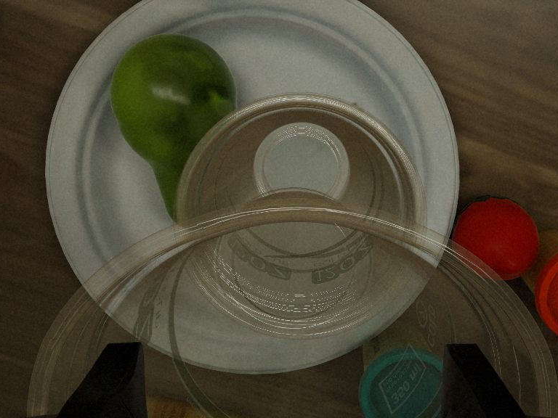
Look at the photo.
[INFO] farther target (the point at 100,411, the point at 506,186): point at 506,186
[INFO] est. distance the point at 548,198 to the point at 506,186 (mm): 26
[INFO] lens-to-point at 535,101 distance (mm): 359
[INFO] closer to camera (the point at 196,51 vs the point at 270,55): point at 196,51
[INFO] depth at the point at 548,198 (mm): 372
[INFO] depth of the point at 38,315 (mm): 399
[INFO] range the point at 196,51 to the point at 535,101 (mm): 186
